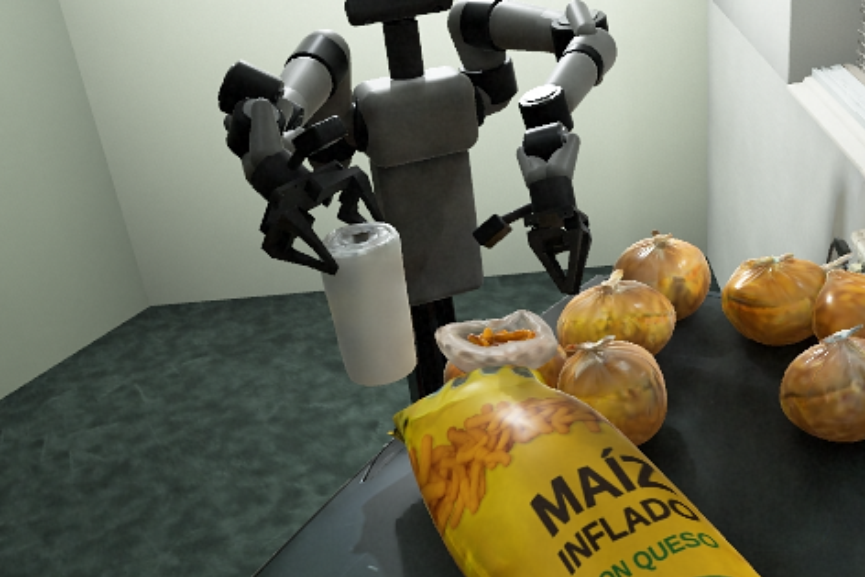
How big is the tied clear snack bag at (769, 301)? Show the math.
True size ≈ 12.9 cm
Edges: (760, 342), (781, 254)
Apparent size = √((781 − 760)² + (342 − 254)²) = 90 px
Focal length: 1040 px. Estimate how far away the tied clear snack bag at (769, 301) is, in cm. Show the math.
Depth = focal length × true size ÷ apparent size = 1040 × 12.9 ÷ 90 = 149.1 cm
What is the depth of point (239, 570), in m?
2.804
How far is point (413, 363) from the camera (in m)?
1.200
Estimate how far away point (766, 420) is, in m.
1.344
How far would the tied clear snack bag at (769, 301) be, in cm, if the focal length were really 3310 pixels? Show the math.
Depth = focal length × true size ÷ apparent size = 3310 × 12.9 ÷ 90 = 474.4 cm
